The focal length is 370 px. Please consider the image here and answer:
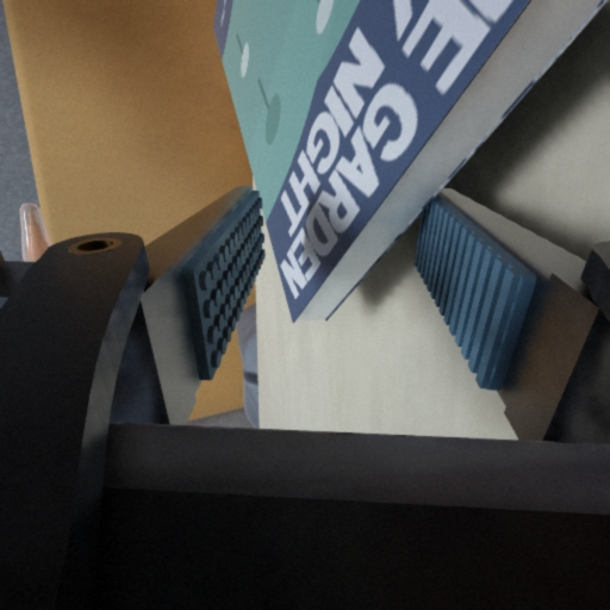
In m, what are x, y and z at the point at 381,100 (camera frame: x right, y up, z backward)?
(0.018, 0.049, -0.089)

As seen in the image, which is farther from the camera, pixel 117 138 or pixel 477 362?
pixel 117 138

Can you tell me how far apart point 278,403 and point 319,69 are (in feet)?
0.691

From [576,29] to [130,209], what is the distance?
795 mm

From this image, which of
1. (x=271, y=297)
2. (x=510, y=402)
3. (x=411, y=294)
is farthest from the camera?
(x=271, y=297)

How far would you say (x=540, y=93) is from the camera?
0.303ft

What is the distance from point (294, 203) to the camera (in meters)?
0.135

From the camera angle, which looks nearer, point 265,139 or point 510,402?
point 510,402

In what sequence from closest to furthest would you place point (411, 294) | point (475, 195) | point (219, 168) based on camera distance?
point (475, 195) → point (411, 294) → point (219, 168)

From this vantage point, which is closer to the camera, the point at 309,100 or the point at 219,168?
the point at 309,100

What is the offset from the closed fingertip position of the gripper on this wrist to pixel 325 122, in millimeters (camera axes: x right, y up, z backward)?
(-4, 32, -1)

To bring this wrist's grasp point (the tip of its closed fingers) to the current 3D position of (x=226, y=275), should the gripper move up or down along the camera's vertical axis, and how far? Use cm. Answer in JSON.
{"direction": "down", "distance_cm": 1.8}

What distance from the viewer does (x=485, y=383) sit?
6.4cm

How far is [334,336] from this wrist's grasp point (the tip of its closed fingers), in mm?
87

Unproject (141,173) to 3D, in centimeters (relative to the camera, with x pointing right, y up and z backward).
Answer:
(-32.4, 26.1, -73.5)

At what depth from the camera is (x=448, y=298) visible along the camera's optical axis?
0.083m

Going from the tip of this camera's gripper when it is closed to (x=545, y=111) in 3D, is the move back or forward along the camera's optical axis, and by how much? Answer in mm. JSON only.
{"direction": "back", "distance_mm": 20}

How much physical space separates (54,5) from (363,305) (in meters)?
0.818

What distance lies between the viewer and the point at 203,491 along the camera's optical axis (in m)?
0.024

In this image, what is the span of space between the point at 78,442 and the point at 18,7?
89.3cm

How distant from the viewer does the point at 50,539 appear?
1.5cm

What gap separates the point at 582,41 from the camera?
8.4 centimetres

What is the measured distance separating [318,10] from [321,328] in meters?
0.134

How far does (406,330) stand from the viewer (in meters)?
0.144

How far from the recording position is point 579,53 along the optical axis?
0.277ft

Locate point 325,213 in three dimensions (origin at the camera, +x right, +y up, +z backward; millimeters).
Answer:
(6, 28, -115)

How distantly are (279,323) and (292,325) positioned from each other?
19 mm
